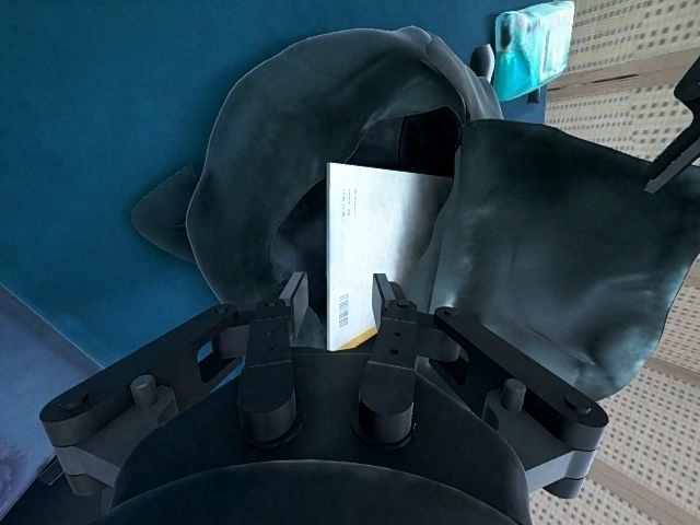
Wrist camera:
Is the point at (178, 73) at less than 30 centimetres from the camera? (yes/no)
yes
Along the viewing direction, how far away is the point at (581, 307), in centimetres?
21.4
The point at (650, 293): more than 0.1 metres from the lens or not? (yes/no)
yes
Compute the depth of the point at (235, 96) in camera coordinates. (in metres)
0.150
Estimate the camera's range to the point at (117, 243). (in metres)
0.160
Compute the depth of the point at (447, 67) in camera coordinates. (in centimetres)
20.3
